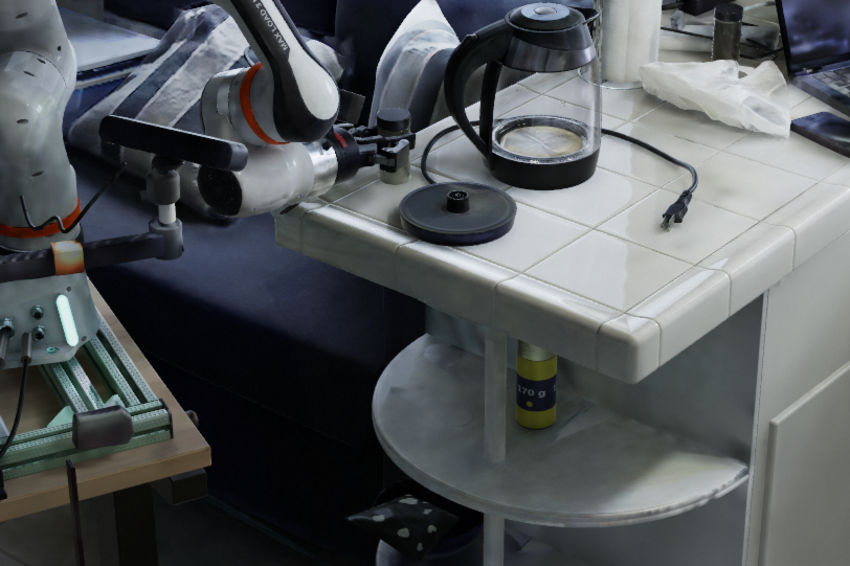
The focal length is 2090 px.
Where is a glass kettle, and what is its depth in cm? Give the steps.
Pixel: (535, 54)
Opposite edges: (522, 6), (522, 189)
Size in pixels = 189 − 6 = 183 px
Real size ≈ 24.1 cm
Depth = focal length × real size ÷ size in pixels = 2090 × 24.1 ÷ 183 = 275.2 cm
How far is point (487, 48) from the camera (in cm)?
270.3
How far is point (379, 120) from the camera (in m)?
2.74
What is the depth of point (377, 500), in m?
3.03
